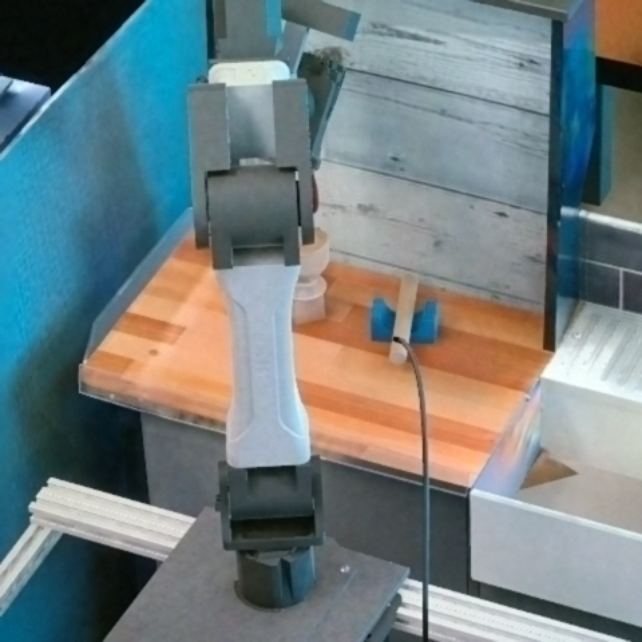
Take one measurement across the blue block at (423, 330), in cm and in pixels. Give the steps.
True size ≈ 3.2 cm
Edge pixels: (423, 309), (423, 343)
Size in pixels = 343 − 309 = 34 px
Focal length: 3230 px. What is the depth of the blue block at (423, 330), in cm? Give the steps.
Distance from the camera = focal length × true size ÷ size in pixels = 3230 × 3.2 ÷ 34 = 304.0 cm
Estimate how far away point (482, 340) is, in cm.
298.8
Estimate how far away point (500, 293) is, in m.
3.019
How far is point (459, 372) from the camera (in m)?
2.952
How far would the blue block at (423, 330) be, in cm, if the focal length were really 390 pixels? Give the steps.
Distance from the camera = focal length × true size ÷ size in pixels = 390 × 3.2 ÷ 34 = 36.7 cm
